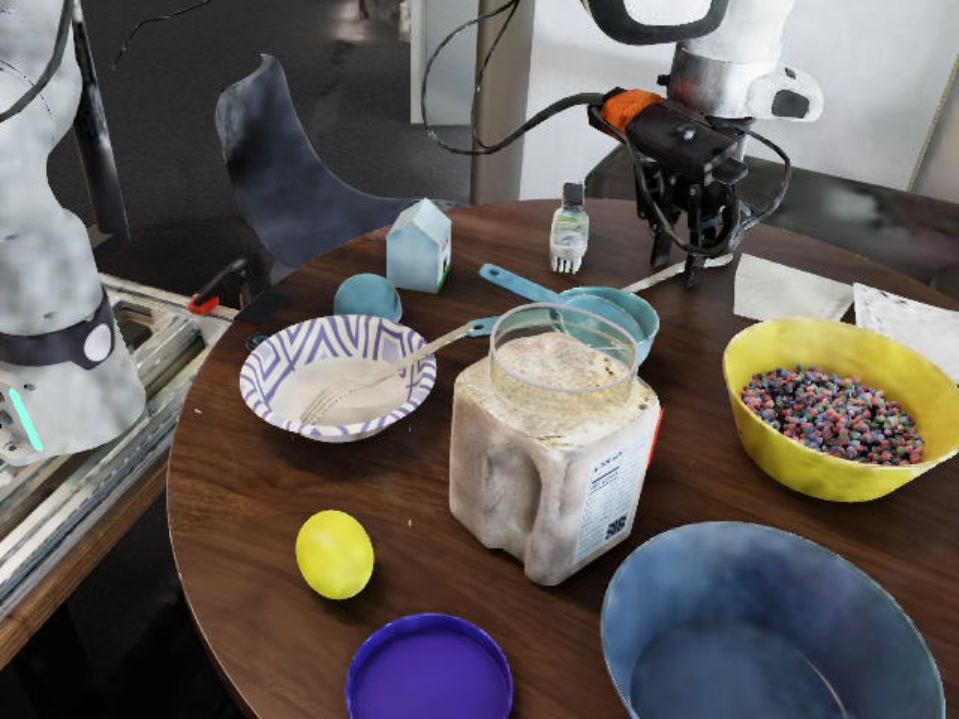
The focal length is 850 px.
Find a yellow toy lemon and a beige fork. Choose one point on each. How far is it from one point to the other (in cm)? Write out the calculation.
Yellow toy lemon: at (319, 547), depth ≈ 50.8 cm
Beige fork: at (342, 384), depth ≈ 64.7 cm
Offset across the image ≈ 9.4 cm
Depth offset = 64.7 - 50.8 = 13.9 cm
Total distance = √(offset across the image² + depth offset²) = √(9.4² + 13.9²) = 16.8 cm
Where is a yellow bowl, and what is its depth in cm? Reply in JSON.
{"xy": [796, 337], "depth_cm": 69.8}
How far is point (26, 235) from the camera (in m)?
0.734
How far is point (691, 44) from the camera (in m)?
0.706
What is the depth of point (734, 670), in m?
0.503
